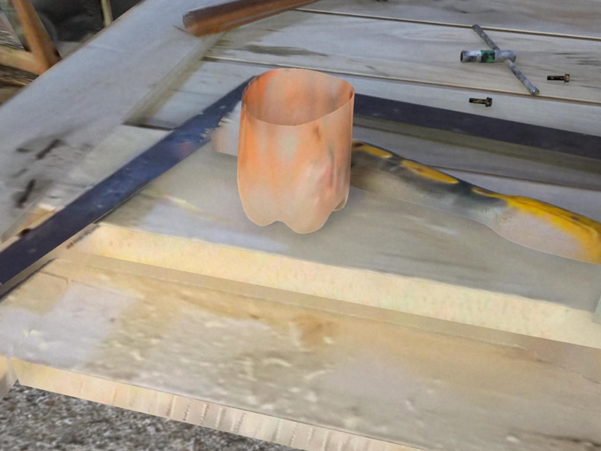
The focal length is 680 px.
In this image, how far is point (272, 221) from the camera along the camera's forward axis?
0.539 m

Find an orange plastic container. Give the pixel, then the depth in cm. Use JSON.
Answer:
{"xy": [298, 161], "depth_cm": 49.0}

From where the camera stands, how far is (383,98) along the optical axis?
28.62 inches

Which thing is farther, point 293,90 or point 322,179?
point 293,90

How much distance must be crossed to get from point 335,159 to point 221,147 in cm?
16.0

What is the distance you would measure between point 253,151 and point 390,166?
0.124 m

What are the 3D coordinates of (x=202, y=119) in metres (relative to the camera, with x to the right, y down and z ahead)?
(-0.100, -0.107, 0.688)

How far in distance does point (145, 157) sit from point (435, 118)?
29.2 centimetres

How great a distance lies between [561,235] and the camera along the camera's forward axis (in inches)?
19.05

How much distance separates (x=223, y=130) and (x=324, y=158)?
164 mm

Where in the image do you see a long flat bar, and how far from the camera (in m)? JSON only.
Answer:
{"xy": [130, 183], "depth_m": 0.595}

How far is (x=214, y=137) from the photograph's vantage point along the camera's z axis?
0.628 meters

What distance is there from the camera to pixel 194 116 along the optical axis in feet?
2.278

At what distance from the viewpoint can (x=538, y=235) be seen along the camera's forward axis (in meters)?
0.492

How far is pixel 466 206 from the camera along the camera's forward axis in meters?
0.527

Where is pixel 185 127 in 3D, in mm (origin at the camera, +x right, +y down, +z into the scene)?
(-115, -98, 676)

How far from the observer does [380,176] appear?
1.841 ft

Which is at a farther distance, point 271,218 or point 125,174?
point 125,174

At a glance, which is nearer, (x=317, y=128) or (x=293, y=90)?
(x=317, y=128)
